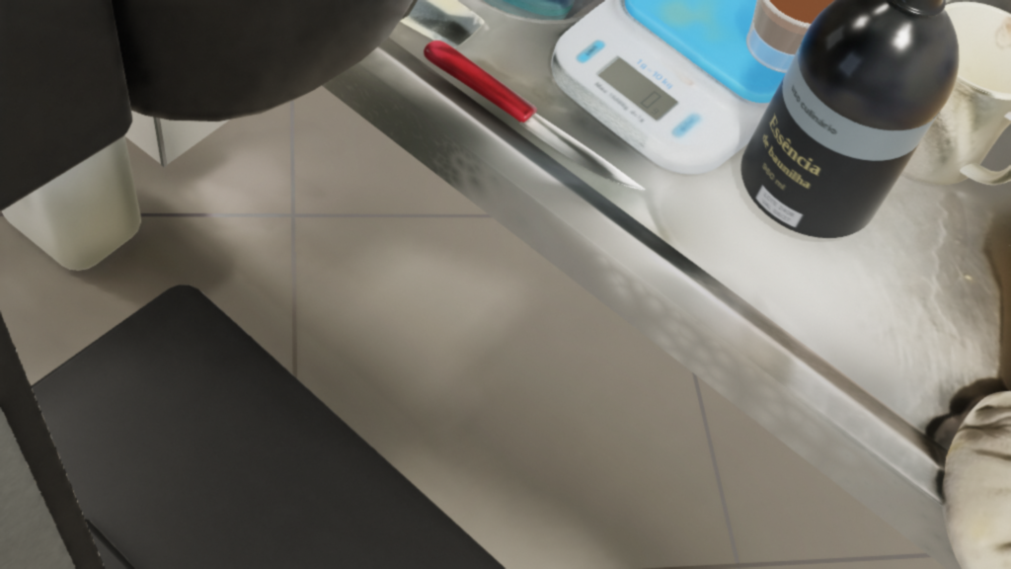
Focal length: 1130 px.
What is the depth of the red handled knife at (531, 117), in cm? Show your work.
True size ≈ 17.4 cm
Endpoints: (427, 44), (631, 187)
Size in the image = sqrt((631 - 427)^2 + (187 - 44)^2) = 249 px
Depth = focal length * true size / size in the image = 1130 * 17.4 / 249 = 79.0 cm
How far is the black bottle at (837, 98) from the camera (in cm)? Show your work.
True size ≈ 8.9 cm
Endpoints: (786, 72), (920, 142)
Size in the image = sqrt((920 - 786)^2 + (142 - 72)^2) = 151 px
Depth = focal length * true size / size in the image = 1130 * 8.9 / 151 = 66.6 cm
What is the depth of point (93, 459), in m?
1.135
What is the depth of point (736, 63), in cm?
78.0
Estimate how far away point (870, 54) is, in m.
0.631
